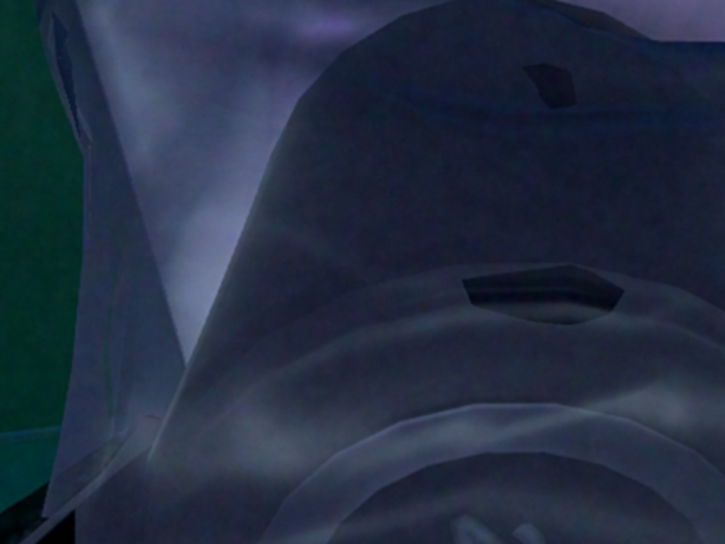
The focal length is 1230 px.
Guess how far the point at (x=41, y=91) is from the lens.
23.7 centimetres
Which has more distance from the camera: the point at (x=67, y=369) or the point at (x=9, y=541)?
The point at (x=67, y=369)
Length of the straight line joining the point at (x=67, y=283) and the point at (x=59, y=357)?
1.9 centimetres
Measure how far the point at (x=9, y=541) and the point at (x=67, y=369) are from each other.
16.1 centimetres
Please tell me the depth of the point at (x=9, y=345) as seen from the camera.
26.6 centimetres
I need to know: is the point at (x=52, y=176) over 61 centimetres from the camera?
No
